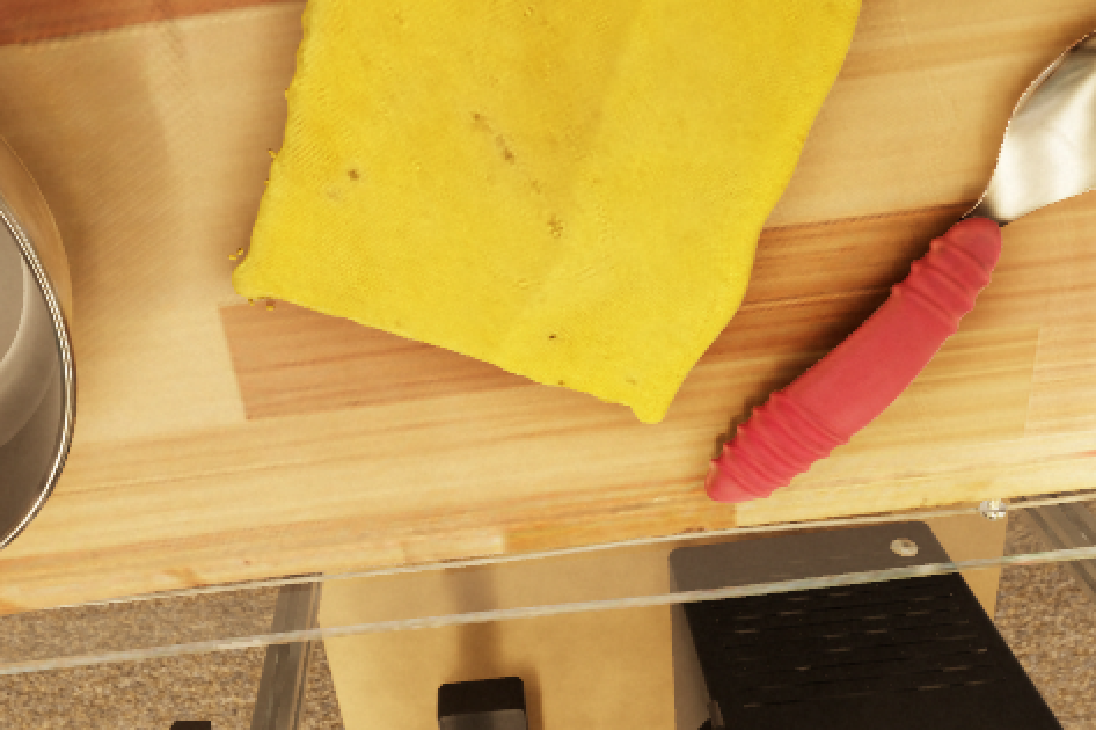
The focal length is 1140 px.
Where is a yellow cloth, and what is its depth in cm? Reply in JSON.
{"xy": [652, 84], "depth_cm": 22.1}
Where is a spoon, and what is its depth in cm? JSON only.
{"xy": [1053, 119], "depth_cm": 23.2}
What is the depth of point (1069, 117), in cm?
23.2
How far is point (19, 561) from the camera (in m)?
0.30
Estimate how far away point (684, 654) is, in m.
0.69
